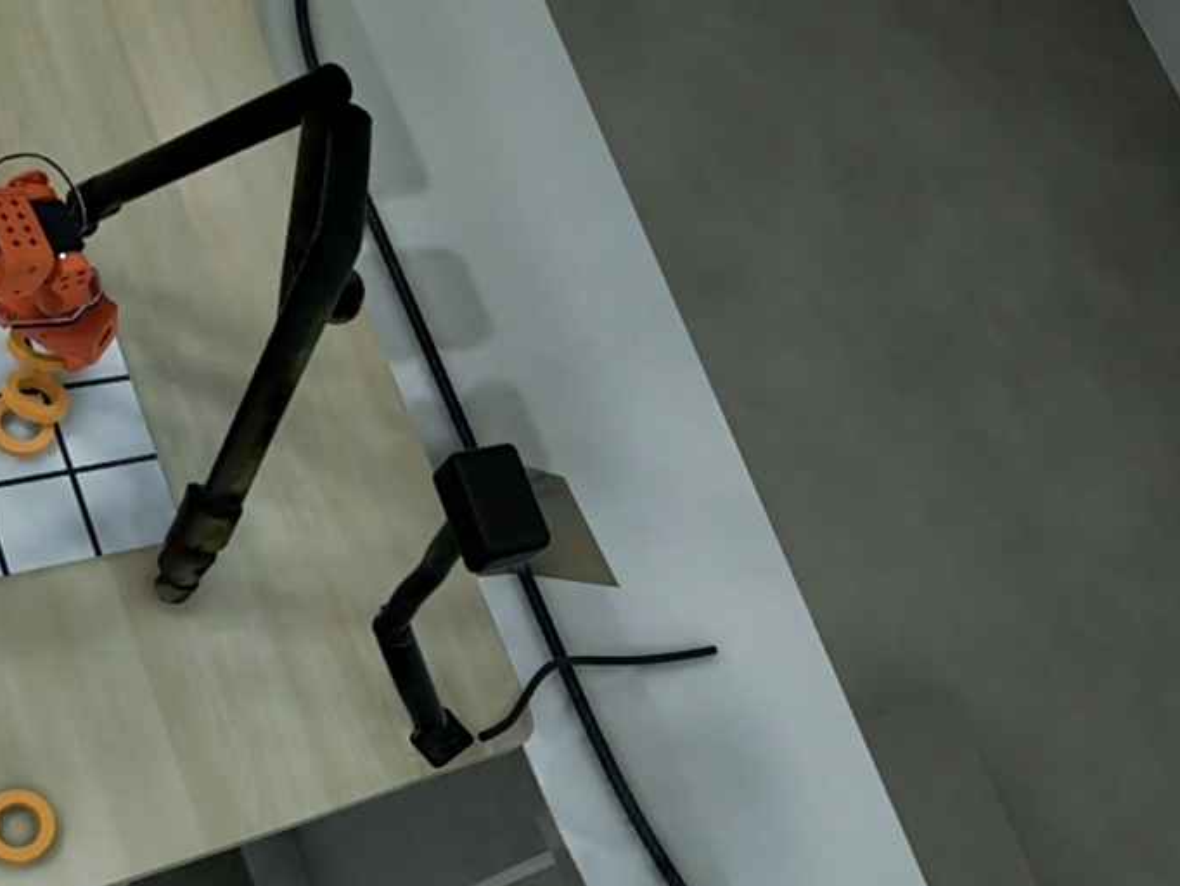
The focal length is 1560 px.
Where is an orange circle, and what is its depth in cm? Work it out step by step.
Location: (47, 821)
Endpoints: (17, 789), (17, 863)
Apparent size = 863 − 789 = 74 px
Physical size ≈ 4.3 cm
Depth = focal length × physical size ÷ apparent size = 1560 × 4.3 ÷ 74 = 90.6 cm
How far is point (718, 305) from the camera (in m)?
2.40
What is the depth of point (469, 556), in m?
0.79
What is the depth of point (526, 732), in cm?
109.4
